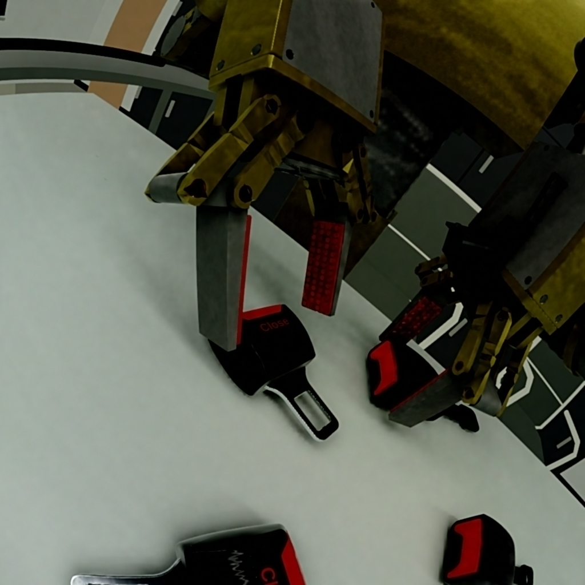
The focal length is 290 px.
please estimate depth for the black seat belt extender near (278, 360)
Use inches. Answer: About 6.0 inches.
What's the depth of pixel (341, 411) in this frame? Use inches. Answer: About 7.2 inches.
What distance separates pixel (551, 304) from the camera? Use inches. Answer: About 4.3 inches.
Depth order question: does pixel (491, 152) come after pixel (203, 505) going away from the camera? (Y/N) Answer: Y.
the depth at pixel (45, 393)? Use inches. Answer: About 3.7 inches.
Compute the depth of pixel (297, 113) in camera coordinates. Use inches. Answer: About 4.1 inches.
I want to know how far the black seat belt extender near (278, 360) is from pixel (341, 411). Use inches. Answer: About 2.6 inches.
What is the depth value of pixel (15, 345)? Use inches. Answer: About 3.8 inches.
